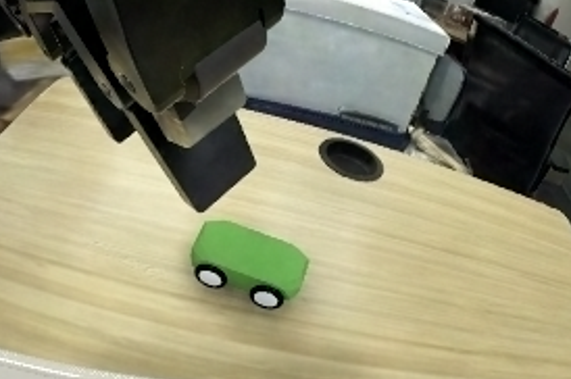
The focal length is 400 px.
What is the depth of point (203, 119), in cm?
7.3
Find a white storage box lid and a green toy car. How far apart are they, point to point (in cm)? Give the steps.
White storage box lid: pixel (349, 3), depth: about 62.0 cm
Green toy car: pixel (269, 261), depth: about 33.1 cm
Gap across the image: about 46.5 cm
Depth gap = 62.0 - 33.1 = 28.9 cm
Distance = sqrt(gap across the image^2 + depth gap^2) = sqrt(46.5^2 + 28.9^2) = 54.7 cm
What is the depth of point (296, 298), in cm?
35.6
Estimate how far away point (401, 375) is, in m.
0.32
